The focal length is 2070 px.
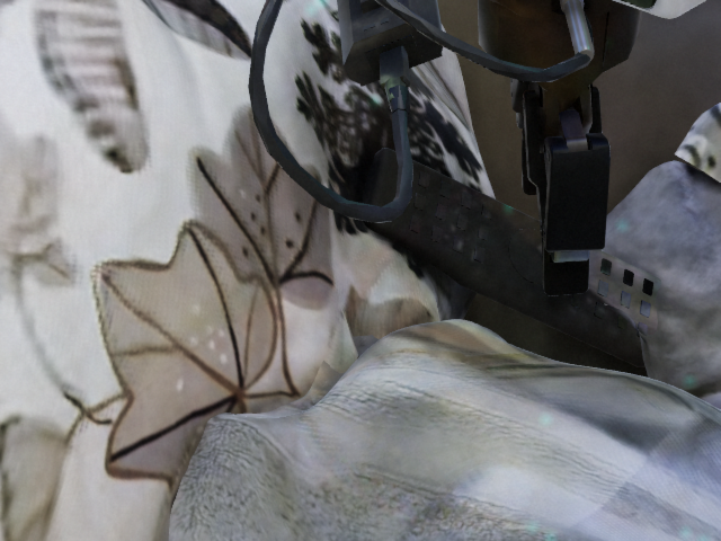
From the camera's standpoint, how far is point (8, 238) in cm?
83.3

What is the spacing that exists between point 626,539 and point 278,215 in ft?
0.688

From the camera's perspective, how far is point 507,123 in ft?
3.809

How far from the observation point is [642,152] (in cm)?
114.3

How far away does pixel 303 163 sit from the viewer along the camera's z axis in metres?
0.945

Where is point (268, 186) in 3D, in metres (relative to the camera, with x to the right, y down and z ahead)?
(-0.041, -0.037, 0.919)

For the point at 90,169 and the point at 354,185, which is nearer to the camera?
the point at 90,169

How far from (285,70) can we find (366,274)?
103 mm

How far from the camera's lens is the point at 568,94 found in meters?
0.929

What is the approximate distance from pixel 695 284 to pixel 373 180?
0.186 metres

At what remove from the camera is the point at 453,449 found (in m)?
0.888

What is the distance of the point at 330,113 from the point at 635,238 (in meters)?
0.187

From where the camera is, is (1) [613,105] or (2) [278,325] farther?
(1) [613,105]

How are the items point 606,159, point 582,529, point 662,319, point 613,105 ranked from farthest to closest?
point 613,105 > point 662,319 > point 606,159 > point 582,529

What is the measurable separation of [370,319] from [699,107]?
29.4 centimetres

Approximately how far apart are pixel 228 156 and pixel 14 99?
0.097 m

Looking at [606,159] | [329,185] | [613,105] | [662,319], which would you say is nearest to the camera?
[606,159]

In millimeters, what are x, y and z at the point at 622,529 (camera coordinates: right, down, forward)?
(109, 107, 857)

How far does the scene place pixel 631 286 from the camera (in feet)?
3.462

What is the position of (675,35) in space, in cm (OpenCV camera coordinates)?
(18.1, -13.5, 118.8)

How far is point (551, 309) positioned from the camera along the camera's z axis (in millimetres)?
1026

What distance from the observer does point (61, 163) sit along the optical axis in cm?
86.1

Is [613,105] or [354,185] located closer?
[354,185]
